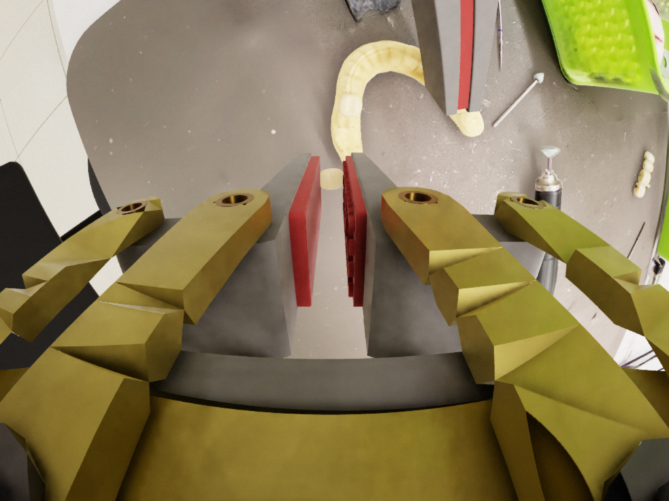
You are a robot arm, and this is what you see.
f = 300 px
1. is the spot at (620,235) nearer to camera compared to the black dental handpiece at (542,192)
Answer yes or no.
No
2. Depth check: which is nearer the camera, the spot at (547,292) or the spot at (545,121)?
The spot at (547,292)
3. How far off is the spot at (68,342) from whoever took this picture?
Approximately 1.6 cm
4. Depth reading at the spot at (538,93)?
Approximately 11.4 cm
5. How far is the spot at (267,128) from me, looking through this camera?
Approximately 12.9 cm
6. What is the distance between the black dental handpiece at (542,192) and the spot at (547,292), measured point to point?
Approximately 14.2 cm
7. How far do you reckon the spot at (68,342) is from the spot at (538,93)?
Approximately 18.3 cm
